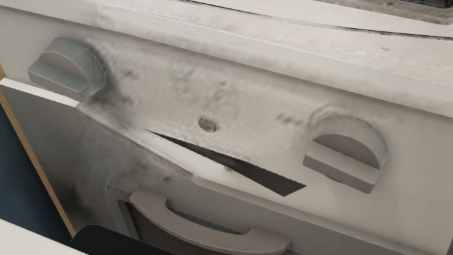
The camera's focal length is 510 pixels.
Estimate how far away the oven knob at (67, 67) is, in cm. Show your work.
Actual size ~ 4.2 cm
Edges: (39, 55), (104, 83)
Size in pixels = sqrt((104 - 39)**2 + (83 - 55)**2) = 71 px
Distance from the camera = focal length * actual size / size in pixels = 510 * 4.2 / 71 = 30.2 cm
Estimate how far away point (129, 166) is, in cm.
37.5
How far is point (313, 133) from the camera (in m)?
0.271
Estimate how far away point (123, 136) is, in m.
0.352
